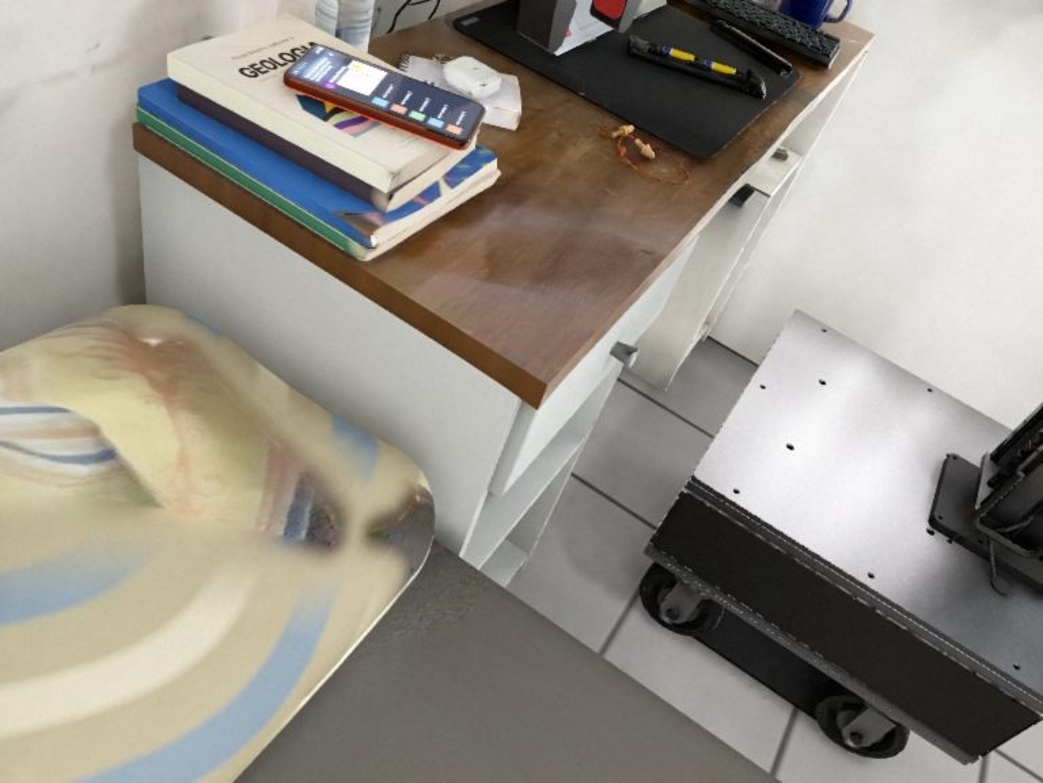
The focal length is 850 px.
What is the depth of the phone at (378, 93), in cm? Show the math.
Actual size ≈ 17.0 cm
Opposite edges: (294, 62), (477, 130)
Apparent size = √((477 − 294)² + (130 − 62)²) = 195 px
Distance from the camera = focal length × actual size / apparent size = 850 × 17.0 / 195 = 74.1 cm
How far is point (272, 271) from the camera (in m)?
0.759
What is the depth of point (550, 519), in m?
1.533
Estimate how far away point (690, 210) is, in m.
0.909
